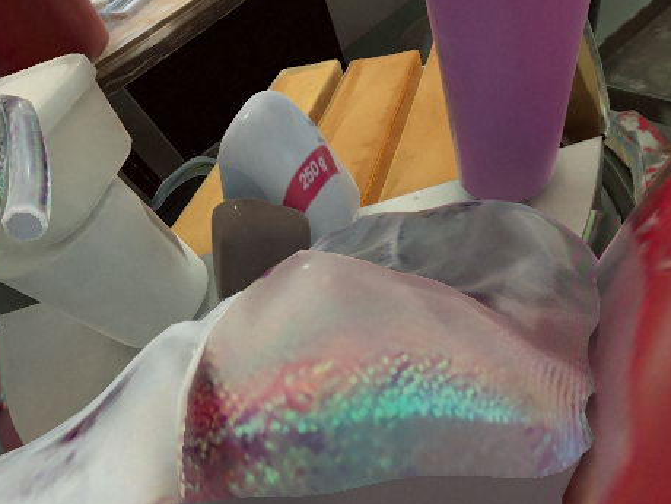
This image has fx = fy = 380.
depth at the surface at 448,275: 11.4 centimeters
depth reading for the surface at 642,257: 12.3 centimeters
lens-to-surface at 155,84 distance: 120.0 centimeters
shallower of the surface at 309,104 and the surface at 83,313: the surface at 83,313
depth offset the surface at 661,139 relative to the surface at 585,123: -7.1 centimeters
